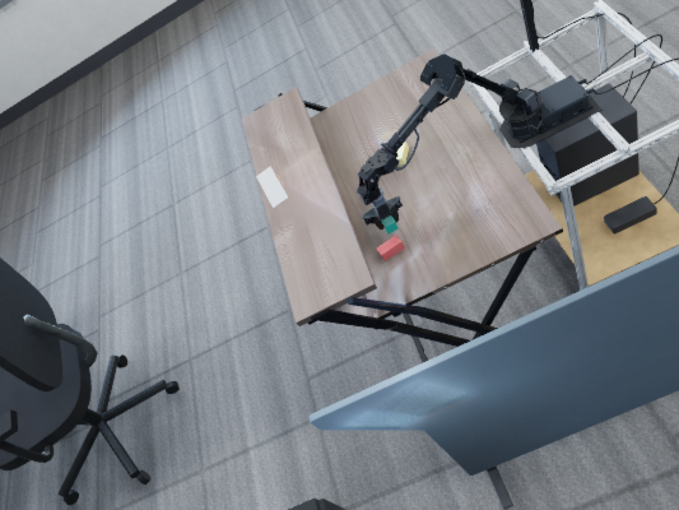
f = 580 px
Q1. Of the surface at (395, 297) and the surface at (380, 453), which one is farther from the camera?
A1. The surface at (380, 453)

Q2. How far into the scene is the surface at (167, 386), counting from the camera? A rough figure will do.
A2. Around 2.4 m

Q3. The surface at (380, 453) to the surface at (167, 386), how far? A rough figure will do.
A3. Around 1.0 m

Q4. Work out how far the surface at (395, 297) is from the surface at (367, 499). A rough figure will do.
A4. Around 0.9 m

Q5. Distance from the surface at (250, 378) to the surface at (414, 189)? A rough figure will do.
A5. Around 1.2 m

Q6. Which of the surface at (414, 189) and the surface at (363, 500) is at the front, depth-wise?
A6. The surface at (414, 189)

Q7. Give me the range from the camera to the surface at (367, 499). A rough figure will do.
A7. Around 1.9 m

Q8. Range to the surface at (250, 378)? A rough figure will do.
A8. Around 2.3 m

